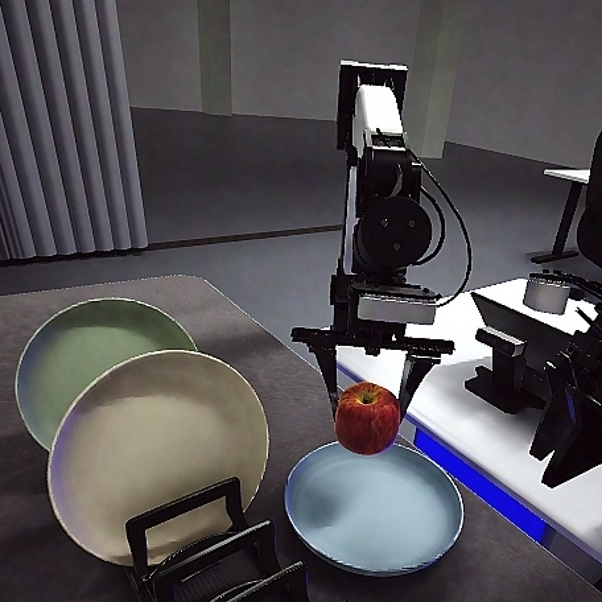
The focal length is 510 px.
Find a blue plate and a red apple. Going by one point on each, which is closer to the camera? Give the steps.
Blue plate: pixel (382, 526), depth ≈ 54.5 cm
Red apple: pixel (370, 412), depth ≈ 49.4 cm
Compare the depths: 49.4 < 54.5
Answer: red apple
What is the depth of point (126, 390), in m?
0.453
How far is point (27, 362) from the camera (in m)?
0.523
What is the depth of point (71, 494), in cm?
42.9
